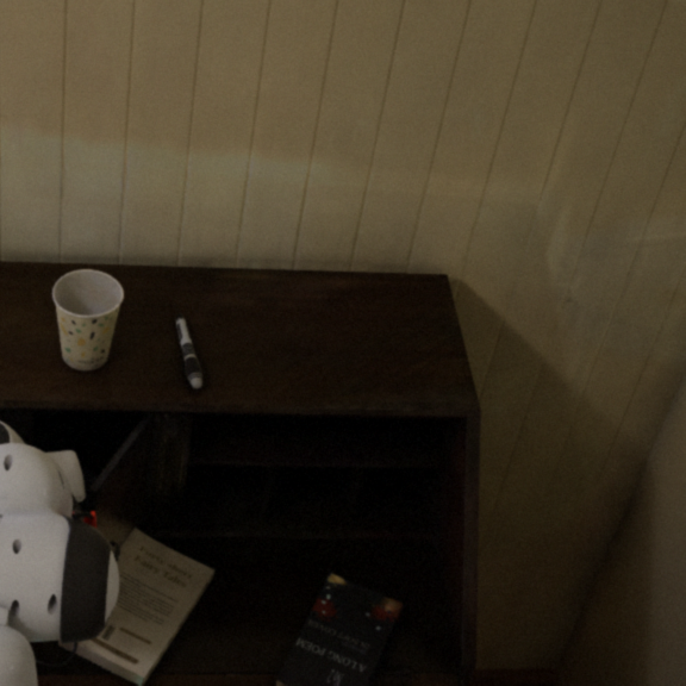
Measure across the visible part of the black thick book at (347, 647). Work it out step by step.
True size ≈ 11.2 cm
Edge pixels: (302, 627), (382, 663)
Apparent size = √((382 − 302)² + (663 − 627)²) = 88 px
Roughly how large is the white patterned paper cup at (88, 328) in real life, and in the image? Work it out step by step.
True size ≈ 13.2 cm
Edge pixels: (88, 269), (88, 370)
Apparent size = 370 − 269 = 101 px
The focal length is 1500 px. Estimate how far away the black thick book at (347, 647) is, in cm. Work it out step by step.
Distance from the camera = focal length × true size / apparent size = 1500 × 11.2 / 88 = 190.9 cm
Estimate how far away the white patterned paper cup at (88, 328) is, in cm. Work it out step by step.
Distance from the camera = focal length × true size / apparent size = 1500 × 13.2 / 101 = 196.0 cm
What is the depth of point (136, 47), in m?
1.880
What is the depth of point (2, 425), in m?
1.717
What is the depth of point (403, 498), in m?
2.170
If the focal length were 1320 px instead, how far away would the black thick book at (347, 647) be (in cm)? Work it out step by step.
Distance from the camera = focal length × true size / apparent size = 1320 × 11.2 / 88 = 168.0 cm
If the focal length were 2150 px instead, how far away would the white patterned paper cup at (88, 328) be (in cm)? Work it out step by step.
Distance from the camera = focal length × true size / apparent size = 2150 × 13.2 / 101 = 281.0 cm
